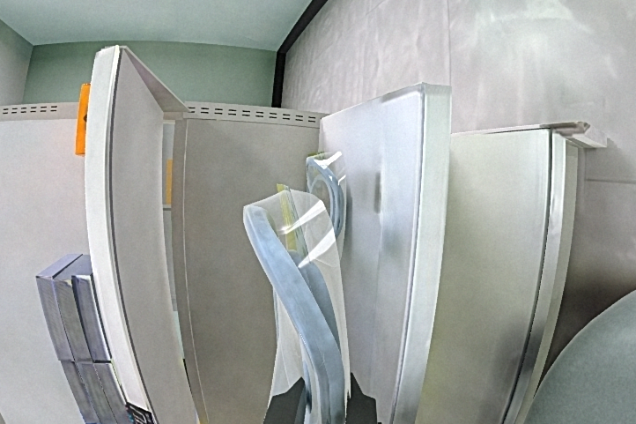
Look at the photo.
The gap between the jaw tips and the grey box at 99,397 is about 24 centimetres.
